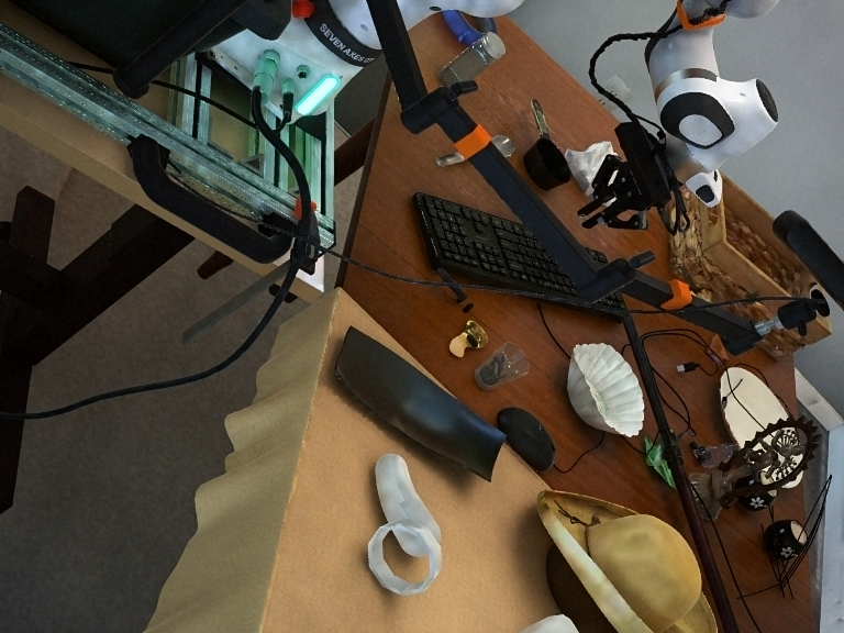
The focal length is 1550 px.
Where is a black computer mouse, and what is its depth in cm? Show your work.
Location: (534, 440)
Endpoints: (501, 409), (553, 462)
Span in the image = sqrt((553 - 501)**2 + (462 - 409)**2) = 74 px
Real span ~ 10.2 cm
Distance from the camera = focal length * real span / span in the image = 1550 * 10.2 / 74 = 213.6 cm
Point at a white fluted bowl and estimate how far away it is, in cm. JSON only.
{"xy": [595, 363], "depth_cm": 233.5}
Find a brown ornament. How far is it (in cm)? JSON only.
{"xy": [718, 493], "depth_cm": 237.0}
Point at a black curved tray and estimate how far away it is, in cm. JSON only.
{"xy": [444, 424], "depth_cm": 199.8}
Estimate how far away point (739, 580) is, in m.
2.376
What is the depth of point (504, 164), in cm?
142.1
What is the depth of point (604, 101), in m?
4.289
